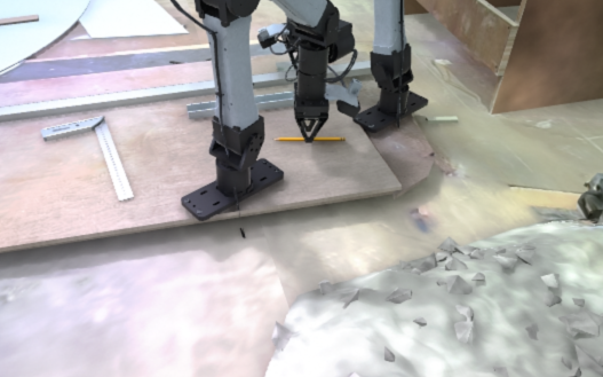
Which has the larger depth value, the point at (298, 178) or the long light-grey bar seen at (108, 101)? the long light-grey bar seen at (108, 101)
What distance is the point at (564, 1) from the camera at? 120.2 cm
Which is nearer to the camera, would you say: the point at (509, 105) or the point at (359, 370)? the point at (359, 370)
